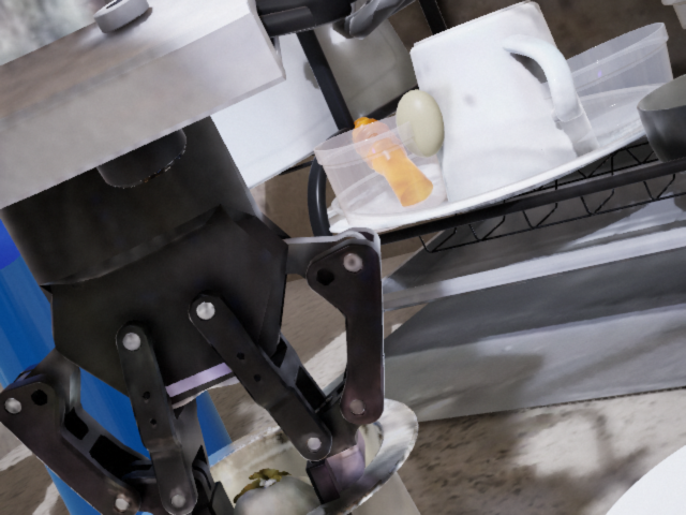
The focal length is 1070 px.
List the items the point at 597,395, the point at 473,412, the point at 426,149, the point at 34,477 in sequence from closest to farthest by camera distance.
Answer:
the point at 597,395 → the point at 473,412 → the point at 426,149 → the point at 34,477

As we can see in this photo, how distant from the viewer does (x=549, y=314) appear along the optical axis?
666 millimetres

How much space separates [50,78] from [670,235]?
389mm

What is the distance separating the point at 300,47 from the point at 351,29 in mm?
530

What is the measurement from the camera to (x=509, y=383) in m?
0.590

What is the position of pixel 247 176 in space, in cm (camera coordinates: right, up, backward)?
(-6.1, 5.1, -68.0)

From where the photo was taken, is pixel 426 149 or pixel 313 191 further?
pixel 313 191

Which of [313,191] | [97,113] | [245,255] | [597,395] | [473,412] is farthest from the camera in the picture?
[313,191]

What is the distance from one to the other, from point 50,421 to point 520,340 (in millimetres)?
358

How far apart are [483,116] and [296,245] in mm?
319

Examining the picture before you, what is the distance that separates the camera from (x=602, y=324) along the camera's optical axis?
614 mm

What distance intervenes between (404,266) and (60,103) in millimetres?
507

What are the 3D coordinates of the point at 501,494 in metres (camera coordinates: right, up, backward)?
(0.071, -0.106, -0.481)

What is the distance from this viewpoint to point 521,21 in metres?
0.635

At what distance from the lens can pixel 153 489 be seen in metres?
0.360

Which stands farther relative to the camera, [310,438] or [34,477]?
[34,477]

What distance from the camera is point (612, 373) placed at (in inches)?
21.49

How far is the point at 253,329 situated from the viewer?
34.2cm

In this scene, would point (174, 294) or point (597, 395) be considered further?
point (597, 395)

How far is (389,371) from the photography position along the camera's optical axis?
0.690m

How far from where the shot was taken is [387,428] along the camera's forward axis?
393mm

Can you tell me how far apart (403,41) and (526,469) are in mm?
489

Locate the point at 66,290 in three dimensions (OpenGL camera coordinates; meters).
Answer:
(-0.088, -0.010, -0.341)
